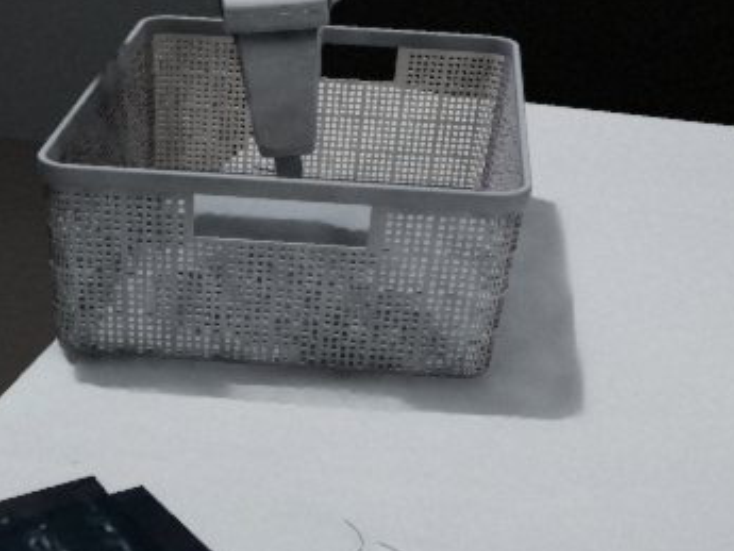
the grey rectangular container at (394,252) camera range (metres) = 0.97
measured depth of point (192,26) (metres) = 1.28
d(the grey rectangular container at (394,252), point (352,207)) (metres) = 0.30
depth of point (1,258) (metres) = 2.82
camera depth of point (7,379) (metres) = 2.40
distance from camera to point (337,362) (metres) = 1.00
